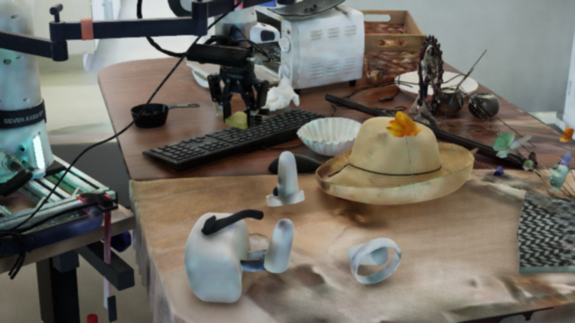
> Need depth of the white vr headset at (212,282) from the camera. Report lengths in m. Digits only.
1.38
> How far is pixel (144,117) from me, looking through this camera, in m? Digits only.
2.12
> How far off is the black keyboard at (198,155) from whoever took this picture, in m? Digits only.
1.92
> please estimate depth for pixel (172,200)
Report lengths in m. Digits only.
1.76
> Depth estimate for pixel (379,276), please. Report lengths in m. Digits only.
1.46
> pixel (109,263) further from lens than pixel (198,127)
No
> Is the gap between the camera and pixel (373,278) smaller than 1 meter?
No
